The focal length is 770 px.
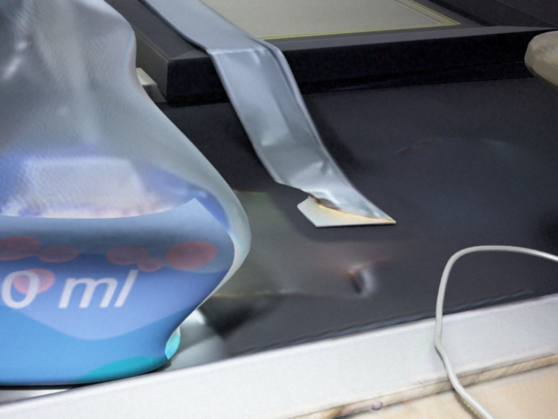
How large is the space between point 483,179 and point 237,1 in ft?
0.748

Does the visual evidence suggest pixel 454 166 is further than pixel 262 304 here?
Yes

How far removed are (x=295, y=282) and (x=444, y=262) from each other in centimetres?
6.5

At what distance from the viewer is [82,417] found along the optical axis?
0.155 m

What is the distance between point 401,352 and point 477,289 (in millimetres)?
112

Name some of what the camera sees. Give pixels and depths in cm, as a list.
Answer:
- white cable (440,300): 20.4 cm
- grey strip (268,86): 38.0 cm

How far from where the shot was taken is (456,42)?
46.3 centimetres

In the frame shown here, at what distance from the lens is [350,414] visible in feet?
0.564

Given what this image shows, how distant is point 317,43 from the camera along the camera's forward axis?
0.430 metres

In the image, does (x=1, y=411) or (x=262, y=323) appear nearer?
(x=1, y=411)

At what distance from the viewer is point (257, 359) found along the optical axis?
17.7cm

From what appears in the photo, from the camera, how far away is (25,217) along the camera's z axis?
18.2 centimetres

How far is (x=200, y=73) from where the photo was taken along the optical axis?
38.4cm

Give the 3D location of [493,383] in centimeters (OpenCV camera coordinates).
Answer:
(5.2, 4.2, 18.8)

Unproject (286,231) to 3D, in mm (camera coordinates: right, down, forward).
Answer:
(3, 9, 306)

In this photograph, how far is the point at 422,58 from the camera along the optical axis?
45.5 centimetres

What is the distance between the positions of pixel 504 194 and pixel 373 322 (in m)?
0.130

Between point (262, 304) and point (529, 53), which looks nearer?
point (529, 53)
